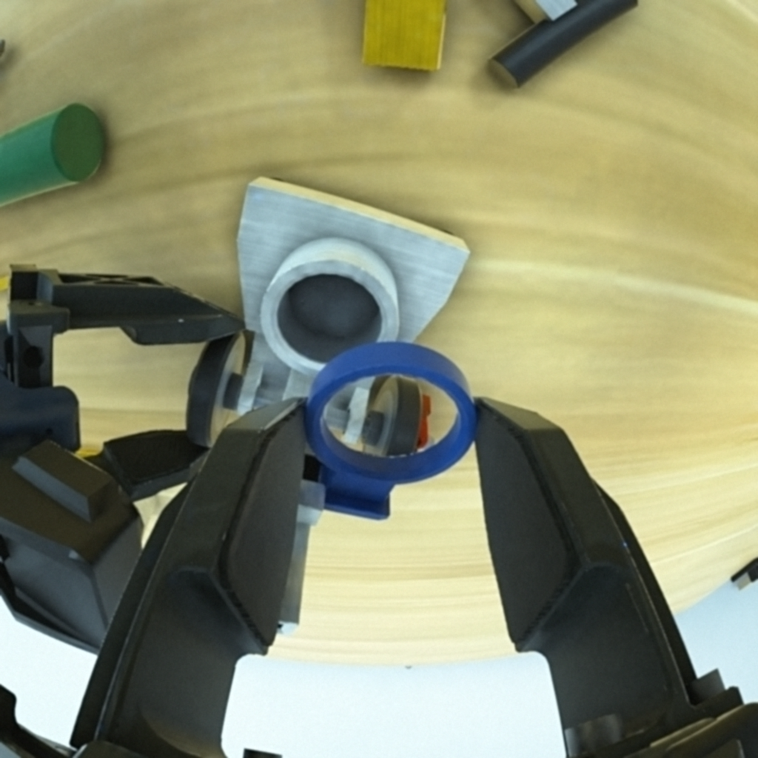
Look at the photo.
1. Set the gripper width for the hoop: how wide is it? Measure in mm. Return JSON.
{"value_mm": 38}
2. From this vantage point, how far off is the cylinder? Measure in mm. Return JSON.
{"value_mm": 80}
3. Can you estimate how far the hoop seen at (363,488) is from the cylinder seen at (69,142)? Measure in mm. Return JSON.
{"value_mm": 146}
